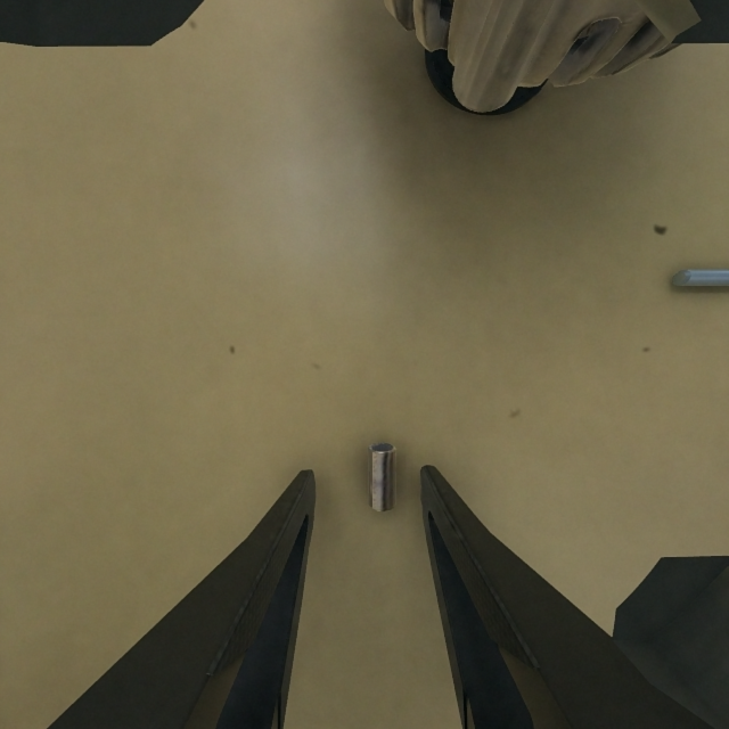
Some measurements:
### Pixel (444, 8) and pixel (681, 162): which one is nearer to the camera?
Pixel (444, 8)

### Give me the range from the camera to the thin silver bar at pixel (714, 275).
0.099 meters

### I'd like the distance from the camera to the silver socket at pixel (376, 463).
0.099 meters

